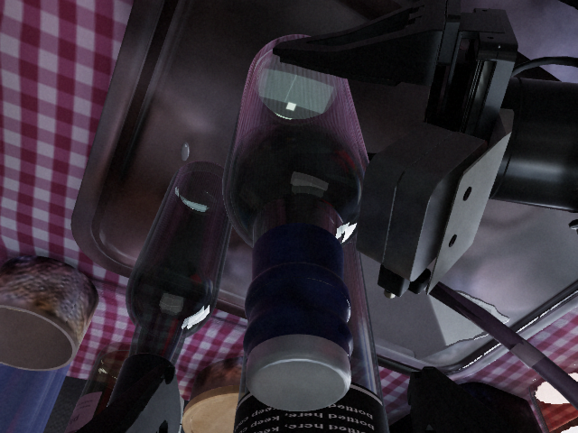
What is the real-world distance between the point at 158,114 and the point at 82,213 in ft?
0.367

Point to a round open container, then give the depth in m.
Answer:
(68,299), 0.361 m

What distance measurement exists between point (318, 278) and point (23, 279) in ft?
1.087

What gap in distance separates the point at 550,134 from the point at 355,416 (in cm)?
14.3

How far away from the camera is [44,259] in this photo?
0.371m

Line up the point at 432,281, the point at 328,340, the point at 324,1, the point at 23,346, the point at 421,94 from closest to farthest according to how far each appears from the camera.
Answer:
the point at 328,340, the point at 432,281, the point at 324,1, the point at 421,94, the point at 23,346

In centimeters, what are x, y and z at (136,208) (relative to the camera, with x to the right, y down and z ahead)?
(-11.9, -0.6, 33.0)

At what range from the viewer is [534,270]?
0.363m

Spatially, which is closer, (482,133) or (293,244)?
(293,244)

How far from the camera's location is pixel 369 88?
266 mm

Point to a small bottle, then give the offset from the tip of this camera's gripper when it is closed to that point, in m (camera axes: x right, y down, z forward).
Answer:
(173, 253), offset (-0.062, -0.022, 0.117)

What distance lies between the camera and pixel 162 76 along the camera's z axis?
264 mm

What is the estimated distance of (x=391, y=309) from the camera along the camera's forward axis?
398 mm

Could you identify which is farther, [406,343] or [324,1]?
[406,343]

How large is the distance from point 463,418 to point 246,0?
23.1 cm

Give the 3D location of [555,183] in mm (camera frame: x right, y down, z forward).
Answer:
(112, -14, 178)

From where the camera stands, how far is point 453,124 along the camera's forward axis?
0.179 m

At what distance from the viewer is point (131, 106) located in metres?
0.277

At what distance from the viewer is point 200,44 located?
0.252 m
